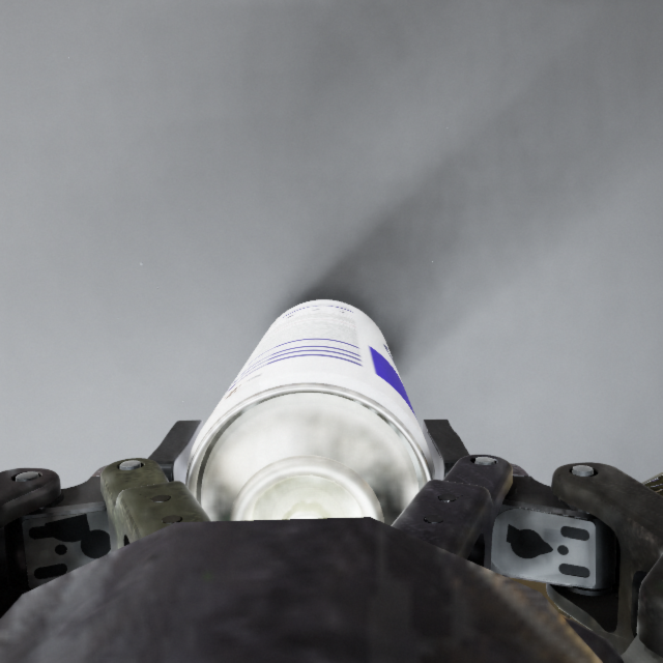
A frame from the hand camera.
(1) Work out how far the surface at [649, 292] is from the camera's viewpoint. Give it in centimetres.
Solution: 32.0 cm.
(2) How far is the surface at [591, 525] from where the picture was taken? Give it in centimetres.
Solution: 13.0 cm.
(3) Next, the distance between the surface at [42, 305] and the surface at [649, 292]. Give it in centimetres.
Solution: 28.2 cm.
(4) Depth-wise, the surface at [330, 459] or the surface at [42, 305]: which comes first?
Solution: The surface at [330, 459].
(5) Give me the direct distance from the surface at [537, 391] to the surface at [591, 525]. Give it in centimetres.
Solution: 20.3 cm.
